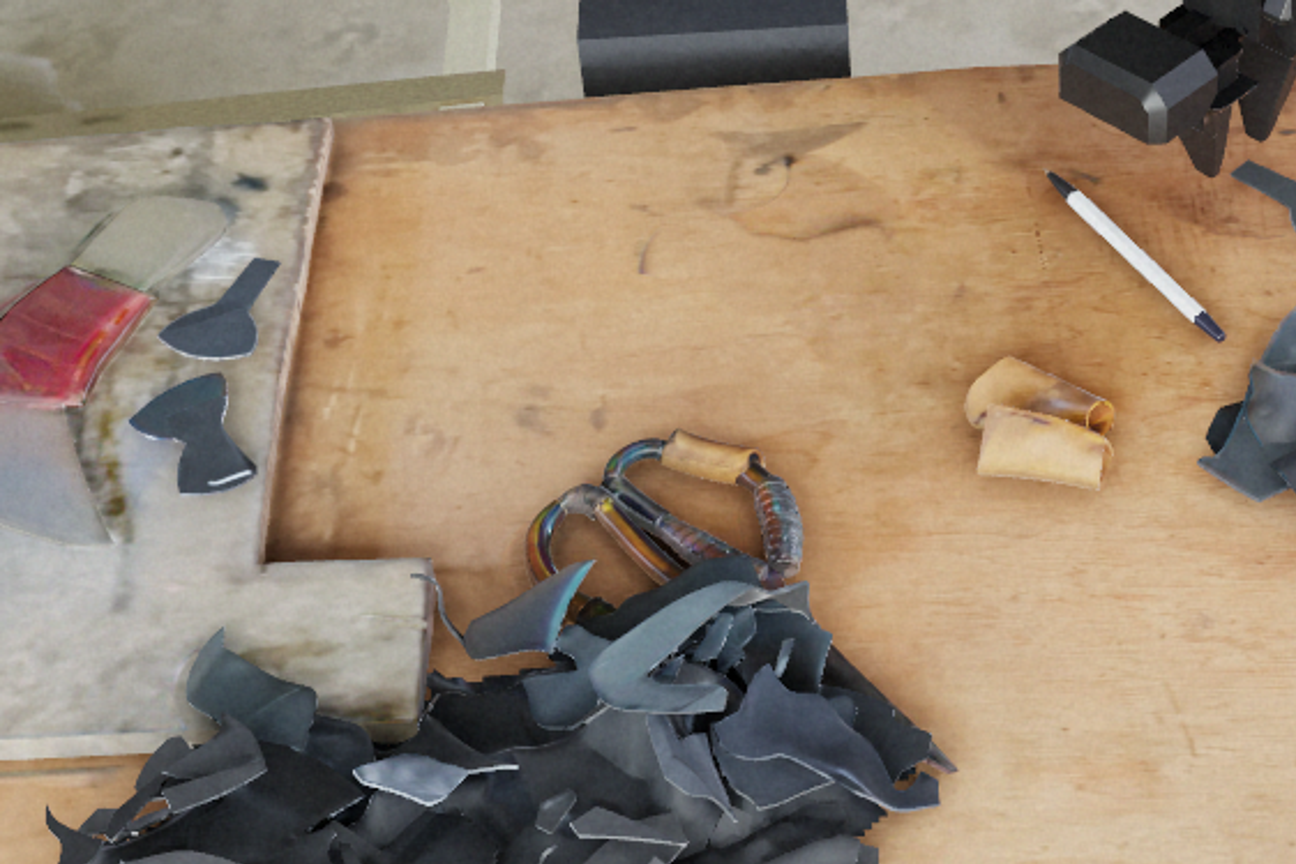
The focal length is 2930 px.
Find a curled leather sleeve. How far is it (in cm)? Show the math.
Pixel: (1082, 464)
Opposite edges: (982, 438), (1111, 459)
Span in the image = sqrt((1111 - 982)^2 + (459 - 438)^2) = 131 px
Real span ≈ 5.7 cm
Depth = focal length * real span / span in the image = 2930 * 5.7 / 131 = 127.5 cm
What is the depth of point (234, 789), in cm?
111.5
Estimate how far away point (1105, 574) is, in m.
1.22
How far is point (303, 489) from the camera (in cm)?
128.7
